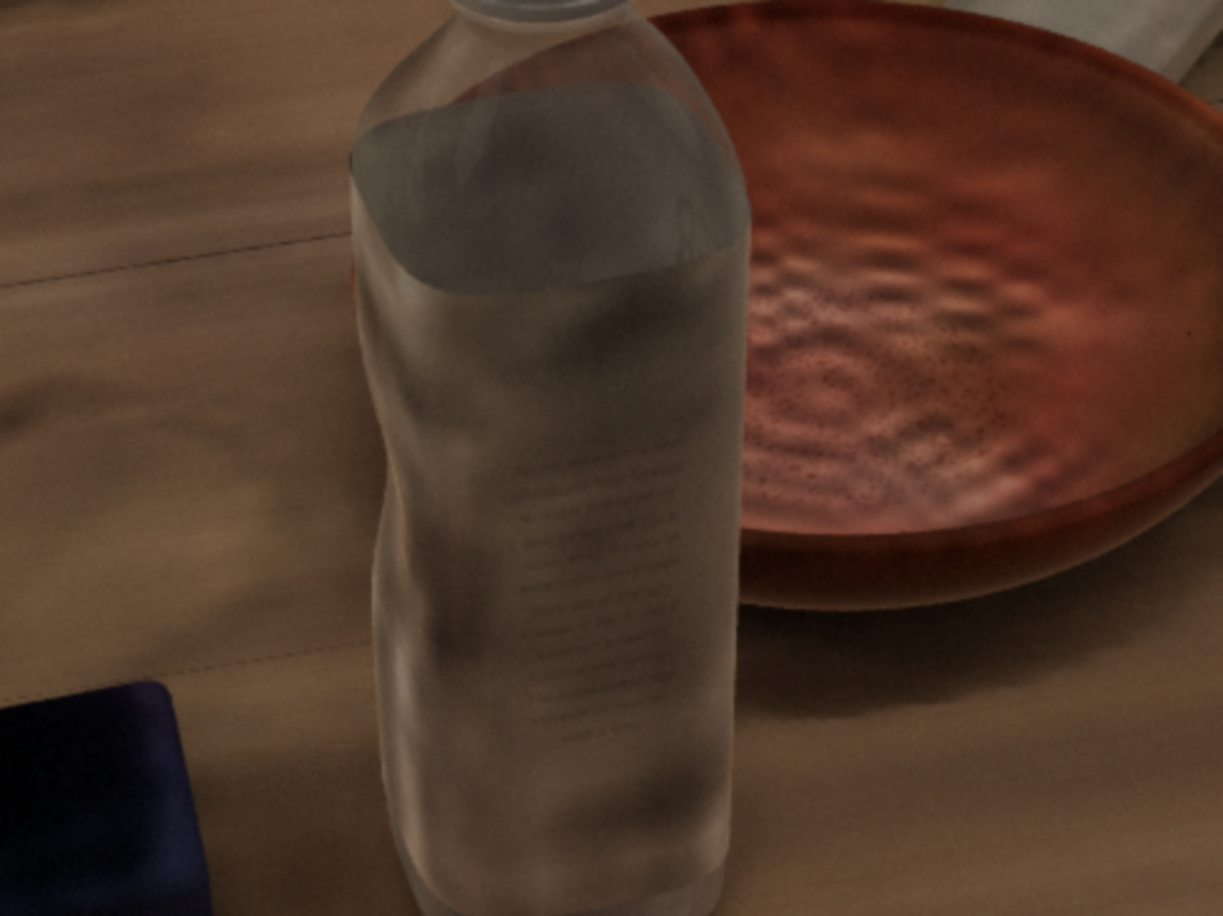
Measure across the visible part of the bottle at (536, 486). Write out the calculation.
True span ≈ 6.1 cm
Edge pixels: (387, 486), (741, 486)
Span in pixels = 741 − 387 = 354 px
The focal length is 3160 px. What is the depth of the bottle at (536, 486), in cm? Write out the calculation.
Distance = focal length × true span / span in pixels = 3160 × 6.1 / 354 = 54.5 cm
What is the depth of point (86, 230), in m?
0.820
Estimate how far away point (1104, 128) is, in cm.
75.1
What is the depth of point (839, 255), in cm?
76.7
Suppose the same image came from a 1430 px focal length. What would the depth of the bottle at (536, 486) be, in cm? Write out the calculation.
Distance = focal length × true span / span in pixels = 1430 × 6.1 / 354 = 24.6 cm
